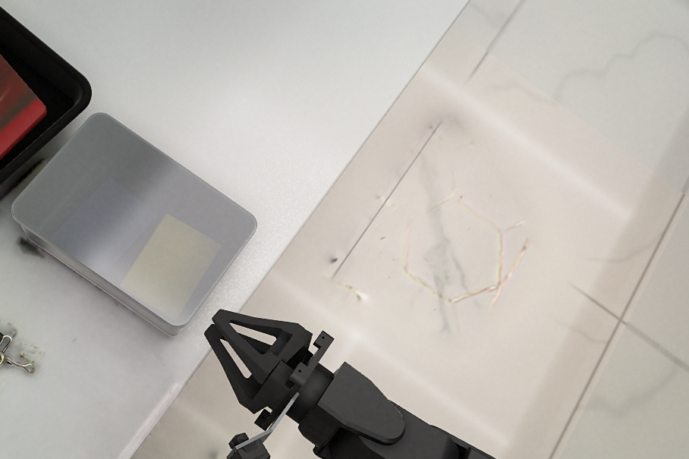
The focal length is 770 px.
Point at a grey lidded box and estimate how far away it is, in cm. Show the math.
Pixel: (143, 236)
Edges: (50, 159), (221, 278)
Span in the image = √((221 − 50)² + (278 − 159)²) = 208 px
Real span ≈ 20.3 cm
Depth = focal length × real span ÷ span in the image = 770 × 20.3 ÷ 208 = 75.1 cm
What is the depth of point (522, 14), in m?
1.945
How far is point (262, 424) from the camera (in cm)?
72.7
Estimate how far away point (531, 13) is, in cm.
195.3
